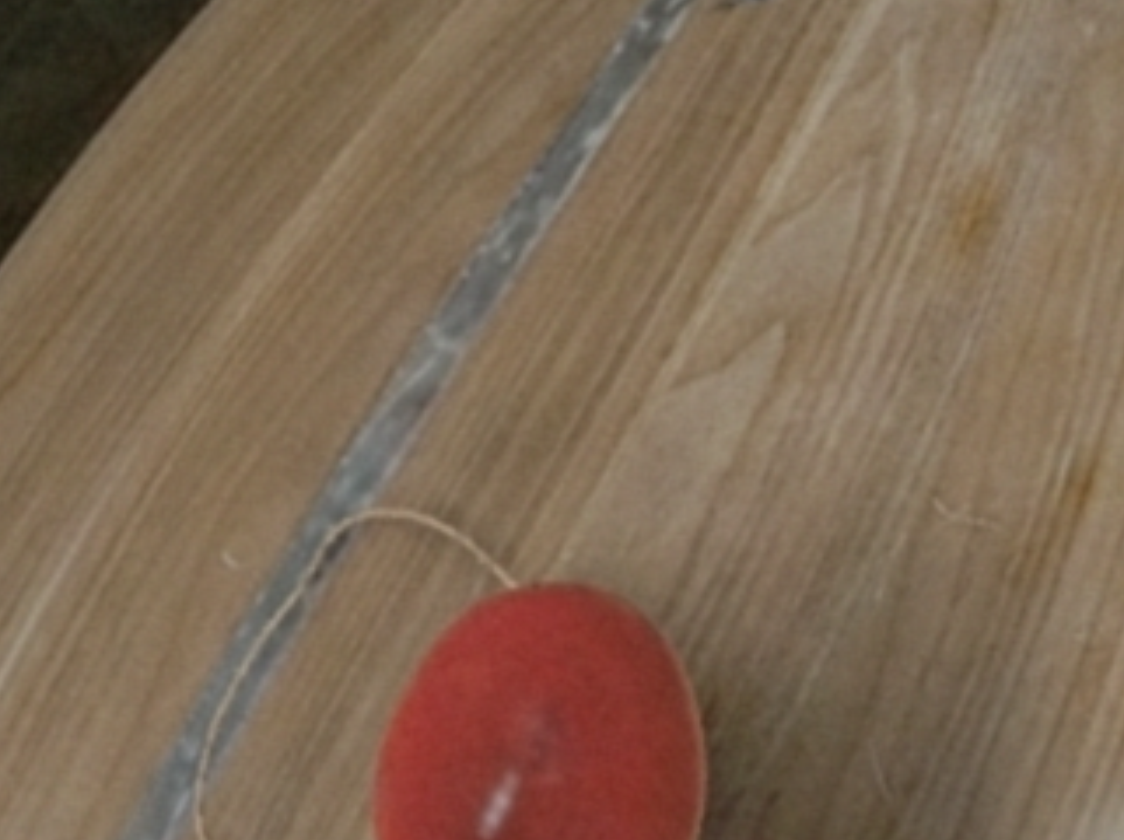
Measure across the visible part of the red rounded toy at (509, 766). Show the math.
Physical size ≈ 7.1 cm
Edge pixels: (374, 766), (702, 766)
Apparent size = 702 − 374 = 328 px
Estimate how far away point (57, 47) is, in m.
0.430
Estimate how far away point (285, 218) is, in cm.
39.6
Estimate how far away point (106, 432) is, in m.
0.378
